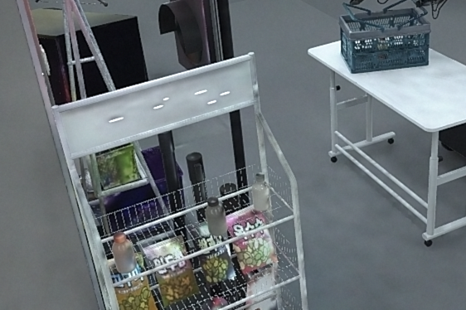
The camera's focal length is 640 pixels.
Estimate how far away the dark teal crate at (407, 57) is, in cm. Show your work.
Physical span ≈ 50.5 cm
Edge pixels: (340, 39), (431, 30)
Span in the image = √((431 - 340)² + (39 - 30)²) = 91 px
Depth = focal length × physical span / span in the image = 640 × 50.5 / 91 = 355.2 cm
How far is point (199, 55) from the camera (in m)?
2.606
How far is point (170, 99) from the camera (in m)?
2.132
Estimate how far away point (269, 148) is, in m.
4.373
